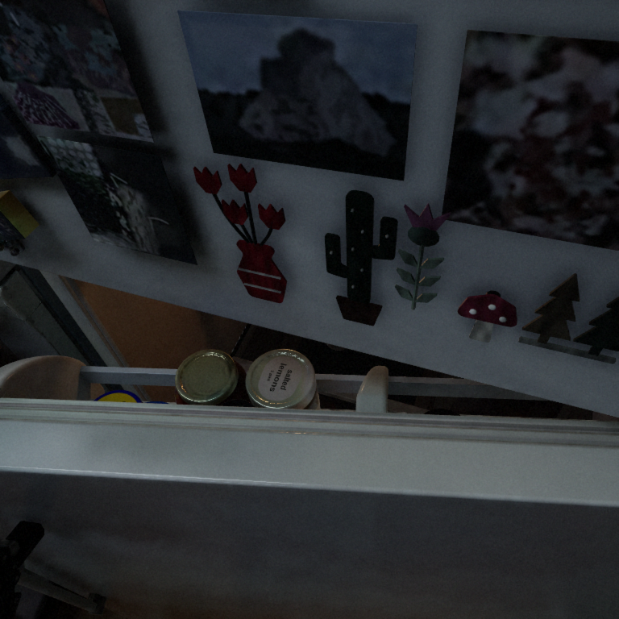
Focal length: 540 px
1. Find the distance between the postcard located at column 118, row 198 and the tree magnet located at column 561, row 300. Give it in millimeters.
255 mm
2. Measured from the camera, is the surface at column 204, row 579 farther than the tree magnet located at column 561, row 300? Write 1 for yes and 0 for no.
1
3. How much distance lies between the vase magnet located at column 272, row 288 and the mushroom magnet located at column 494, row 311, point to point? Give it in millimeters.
136 mm
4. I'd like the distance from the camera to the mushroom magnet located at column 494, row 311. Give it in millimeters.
287 mm
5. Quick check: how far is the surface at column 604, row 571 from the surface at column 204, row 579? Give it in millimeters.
399 mm
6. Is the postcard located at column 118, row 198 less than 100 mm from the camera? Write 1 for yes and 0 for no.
0
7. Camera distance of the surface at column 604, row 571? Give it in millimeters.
424 mm
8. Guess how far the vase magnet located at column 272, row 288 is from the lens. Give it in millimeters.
344 mm
